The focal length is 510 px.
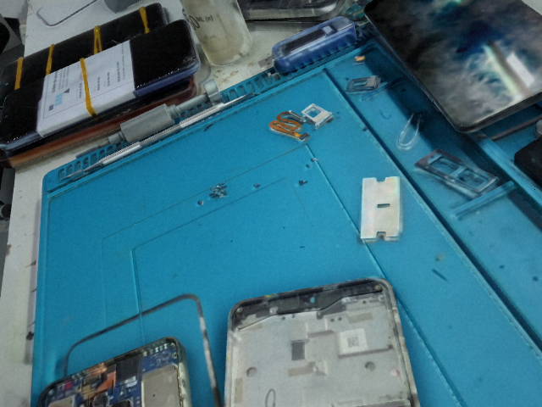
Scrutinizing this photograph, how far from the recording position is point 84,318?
277 millimetres

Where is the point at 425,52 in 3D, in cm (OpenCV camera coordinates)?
(9.3, -9.0, 30.3)

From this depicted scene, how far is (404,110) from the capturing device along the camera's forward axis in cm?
30.4

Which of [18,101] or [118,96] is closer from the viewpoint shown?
[118,96]

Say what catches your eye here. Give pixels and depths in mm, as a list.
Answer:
- long grey card tray [437, 154]: 267 mm
- black phone [146, 52]: 405 mm
- translucent bottle [231, 42]: 388 mm
- blue rounded box [328, 33]: 354 mm
- razor blade [384, 192]: 262 mm

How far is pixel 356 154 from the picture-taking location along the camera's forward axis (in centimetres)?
29.2

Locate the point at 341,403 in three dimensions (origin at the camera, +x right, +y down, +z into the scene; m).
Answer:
(0.027, 0.077, 0.194)

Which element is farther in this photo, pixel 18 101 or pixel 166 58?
pixel 18 101

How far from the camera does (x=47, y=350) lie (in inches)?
10.65

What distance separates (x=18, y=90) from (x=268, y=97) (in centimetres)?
22.6

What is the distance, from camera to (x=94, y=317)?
275 mm

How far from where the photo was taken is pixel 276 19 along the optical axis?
415mm

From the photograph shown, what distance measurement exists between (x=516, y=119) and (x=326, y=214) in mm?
114

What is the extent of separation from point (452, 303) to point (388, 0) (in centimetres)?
23.2

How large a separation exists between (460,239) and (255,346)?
0.343 ft

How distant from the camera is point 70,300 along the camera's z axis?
289 mm

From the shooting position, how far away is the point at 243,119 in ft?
1.149
